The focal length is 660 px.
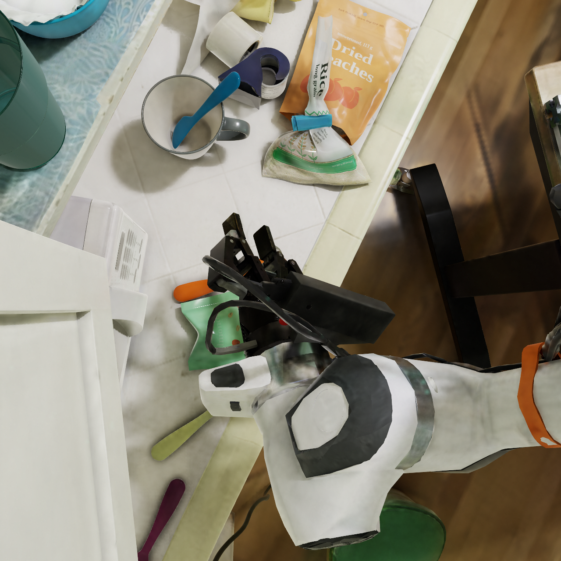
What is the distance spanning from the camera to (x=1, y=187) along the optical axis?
1.696 feet

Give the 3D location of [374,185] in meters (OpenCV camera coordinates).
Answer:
(0.127, -0.129, 0.893)

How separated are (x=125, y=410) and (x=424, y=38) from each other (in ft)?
2.13

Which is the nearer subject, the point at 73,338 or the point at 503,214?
the point at 73,338

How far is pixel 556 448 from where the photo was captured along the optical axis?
72.06 inches

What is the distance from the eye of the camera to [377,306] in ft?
2.06

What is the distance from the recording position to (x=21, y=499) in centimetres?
32.1

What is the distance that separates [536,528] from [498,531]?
10.9 cm

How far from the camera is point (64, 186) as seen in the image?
52.1 cm

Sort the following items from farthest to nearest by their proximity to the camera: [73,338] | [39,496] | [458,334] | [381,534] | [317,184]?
[458,334] > [381,534] > [317,184] > [73,338] > [39,496]

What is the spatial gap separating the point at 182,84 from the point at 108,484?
519mm

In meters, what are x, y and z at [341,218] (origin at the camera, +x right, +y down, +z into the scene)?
(0.083, -0.084, 0.894)

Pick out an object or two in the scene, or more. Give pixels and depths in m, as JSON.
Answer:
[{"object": "tape dispenser", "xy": [251, 93], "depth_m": 0.897}, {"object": "blue knife", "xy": [218, 97], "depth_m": 0.782}, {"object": "green spoon", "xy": [183, 435], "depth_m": 0.861}]

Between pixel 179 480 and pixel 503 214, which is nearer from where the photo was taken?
pixel 179 480

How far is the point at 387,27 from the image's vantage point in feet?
2.93

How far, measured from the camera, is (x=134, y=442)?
0.87m

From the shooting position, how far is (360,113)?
88.1 cm

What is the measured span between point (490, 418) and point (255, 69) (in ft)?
1.74
